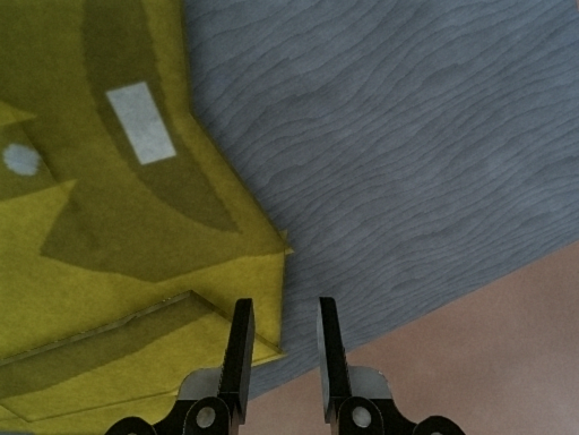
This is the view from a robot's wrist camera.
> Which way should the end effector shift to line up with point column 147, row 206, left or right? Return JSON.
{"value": "left"}
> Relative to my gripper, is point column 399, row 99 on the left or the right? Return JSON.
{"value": "right"}
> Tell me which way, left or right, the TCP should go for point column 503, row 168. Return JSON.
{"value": "right"}
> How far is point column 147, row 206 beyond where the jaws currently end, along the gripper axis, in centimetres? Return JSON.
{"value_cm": 1.2}
